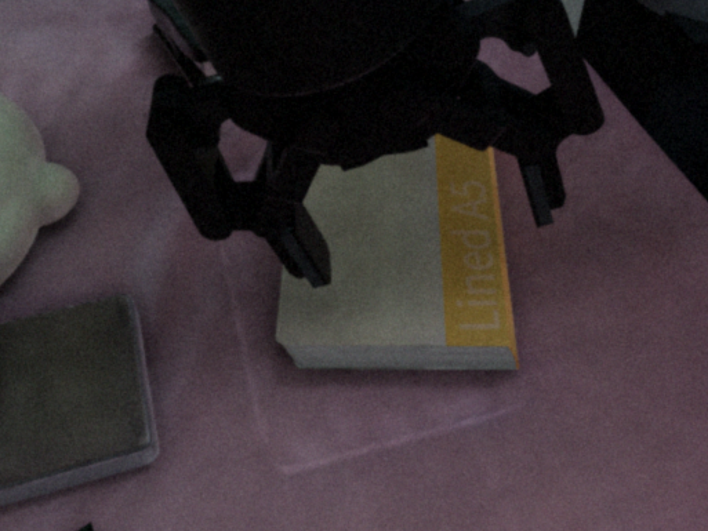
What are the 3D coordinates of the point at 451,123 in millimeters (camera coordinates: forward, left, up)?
(260, -31, 46)

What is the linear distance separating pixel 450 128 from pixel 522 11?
0.043m

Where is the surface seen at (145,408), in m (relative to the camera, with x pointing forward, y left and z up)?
(0.463, 0.115, -0.079)

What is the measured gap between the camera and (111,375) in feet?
1.556

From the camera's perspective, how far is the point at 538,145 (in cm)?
27.7

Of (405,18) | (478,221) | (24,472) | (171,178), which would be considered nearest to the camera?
(405,18)

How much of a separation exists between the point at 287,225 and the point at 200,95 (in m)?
0.064

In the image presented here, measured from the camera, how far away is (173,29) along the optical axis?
634 mm

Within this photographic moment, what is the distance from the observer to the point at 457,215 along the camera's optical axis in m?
0.535

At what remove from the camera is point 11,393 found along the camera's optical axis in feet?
1.536

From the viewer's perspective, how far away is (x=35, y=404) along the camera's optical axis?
464 millimetres

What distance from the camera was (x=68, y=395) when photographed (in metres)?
0.467

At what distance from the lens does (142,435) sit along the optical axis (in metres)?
0.451

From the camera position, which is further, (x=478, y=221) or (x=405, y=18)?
(x=478, y=221)

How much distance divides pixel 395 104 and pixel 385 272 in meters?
0.263

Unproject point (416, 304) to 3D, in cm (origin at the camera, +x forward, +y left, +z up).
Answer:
(49.2, -3.7, -2.3)

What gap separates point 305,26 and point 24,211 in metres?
0.393

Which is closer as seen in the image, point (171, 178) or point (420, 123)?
point (420, 123)

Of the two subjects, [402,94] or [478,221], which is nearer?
[402,94]

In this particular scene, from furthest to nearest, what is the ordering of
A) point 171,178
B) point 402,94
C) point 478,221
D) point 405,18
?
point 478,221, point 171,178, point 402,94, point 405,18

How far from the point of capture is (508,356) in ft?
1.585

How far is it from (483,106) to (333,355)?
9.71 inches

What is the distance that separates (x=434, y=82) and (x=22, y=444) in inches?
12.54
